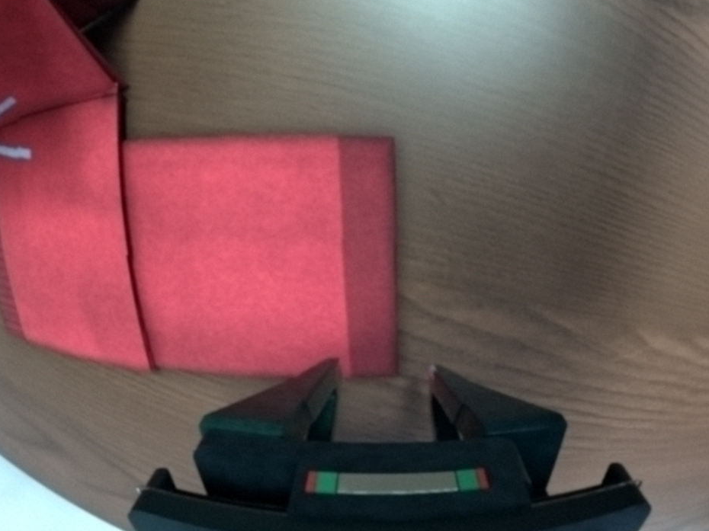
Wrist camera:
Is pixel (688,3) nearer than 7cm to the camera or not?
no
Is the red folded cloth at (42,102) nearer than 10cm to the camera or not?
no
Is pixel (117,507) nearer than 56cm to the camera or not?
yes
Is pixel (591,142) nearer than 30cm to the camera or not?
yes
